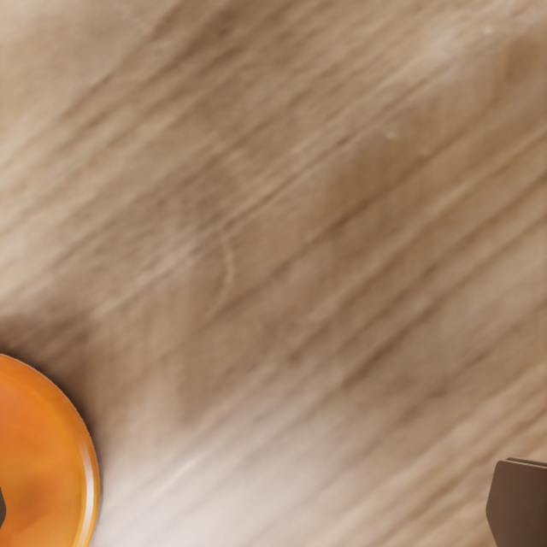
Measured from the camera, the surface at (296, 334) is 5.5 in away.
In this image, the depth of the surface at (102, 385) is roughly 5.4 in.
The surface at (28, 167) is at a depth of 5.6 in.
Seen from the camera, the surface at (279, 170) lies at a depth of 5.6 in.
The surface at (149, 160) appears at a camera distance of 5.6 in.
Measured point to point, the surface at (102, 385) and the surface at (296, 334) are 1.7 in apart.
